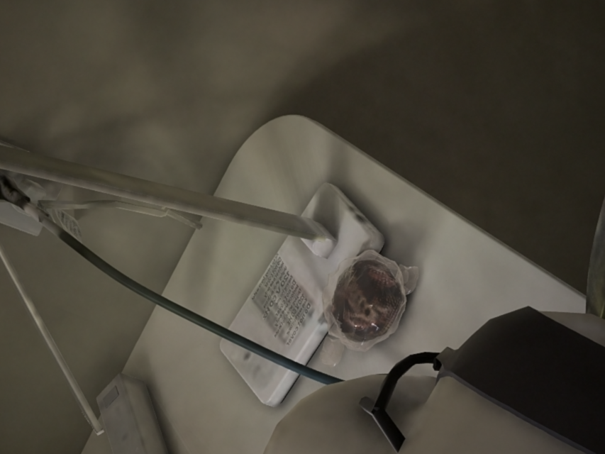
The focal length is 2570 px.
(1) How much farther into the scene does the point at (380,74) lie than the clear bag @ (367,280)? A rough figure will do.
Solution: 0.3 m
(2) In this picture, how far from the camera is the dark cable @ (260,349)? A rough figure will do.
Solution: 2.1 m
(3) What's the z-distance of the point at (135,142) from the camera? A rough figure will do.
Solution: 2.3 m
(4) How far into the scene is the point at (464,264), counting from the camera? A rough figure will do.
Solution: 2.1 m
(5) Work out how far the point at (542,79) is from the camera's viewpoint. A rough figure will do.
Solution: 2.5 m
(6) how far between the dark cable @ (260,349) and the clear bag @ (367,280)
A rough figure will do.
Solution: 0.1 m
